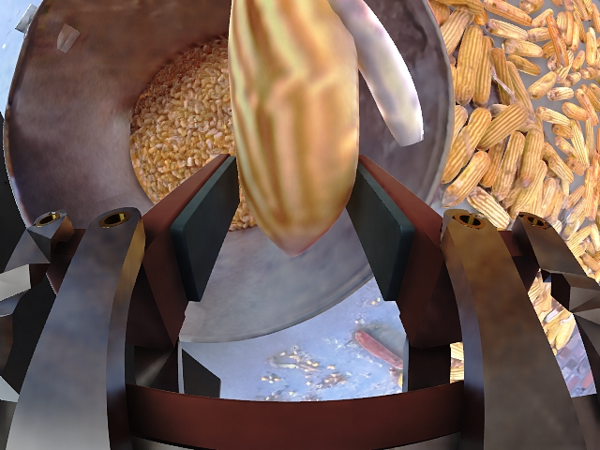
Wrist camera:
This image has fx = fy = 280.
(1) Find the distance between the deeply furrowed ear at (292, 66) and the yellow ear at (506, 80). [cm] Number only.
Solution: 69.6
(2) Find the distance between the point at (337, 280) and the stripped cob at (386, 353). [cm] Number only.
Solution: 53.8
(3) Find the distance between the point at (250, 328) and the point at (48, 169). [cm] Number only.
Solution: 19.9
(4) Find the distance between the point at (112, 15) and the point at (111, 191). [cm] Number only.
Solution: 17.8
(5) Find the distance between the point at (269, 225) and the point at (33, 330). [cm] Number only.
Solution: 22.2
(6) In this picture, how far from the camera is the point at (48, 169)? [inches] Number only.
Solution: 6.1
